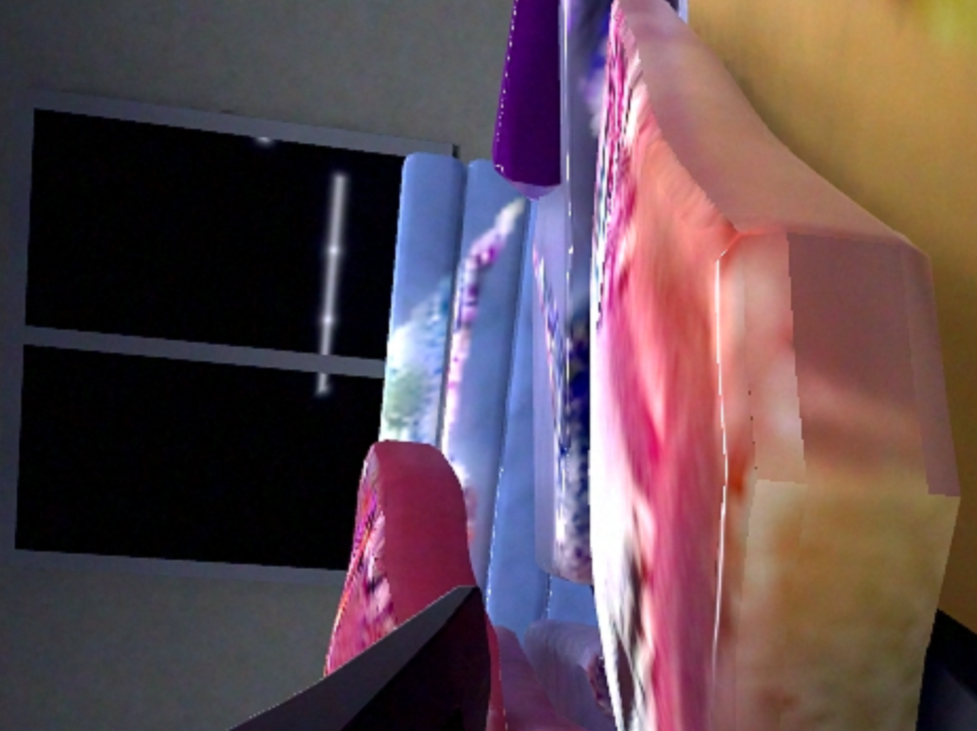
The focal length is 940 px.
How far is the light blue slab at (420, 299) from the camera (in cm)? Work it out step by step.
Real size ≈ 5.4 cm
Endpoints: (391, 297), (452, 302)
Size in pixels = sqrt((452 - 391)^2 + (302 - 297)^2) = 61 px
Depth = focal length * real size / size in pixels = 940 * 5.4 / 61 = 83.2 cm
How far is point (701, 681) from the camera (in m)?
0.10
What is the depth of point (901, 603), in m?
0.08
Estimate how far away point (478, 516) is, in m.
0.89
